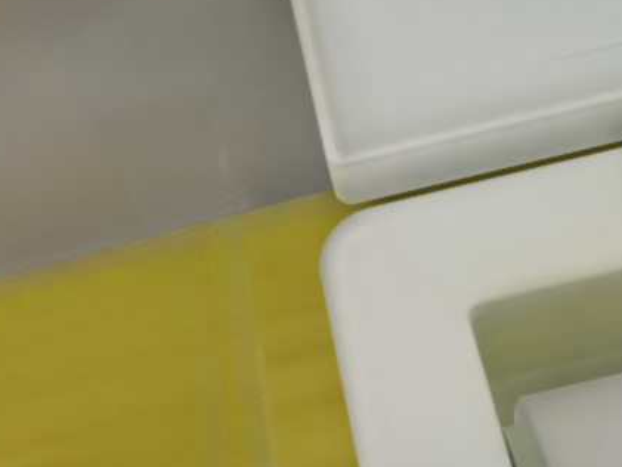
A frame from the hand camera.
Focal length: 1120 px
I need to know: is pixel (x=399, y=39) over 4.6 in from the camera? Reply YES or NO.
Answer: YES
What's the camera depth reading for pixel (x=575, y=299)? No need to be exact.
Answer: approximately 6 in
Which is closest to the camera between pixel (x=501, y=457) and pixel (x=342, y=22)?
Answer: pixel (x=501, y=457)
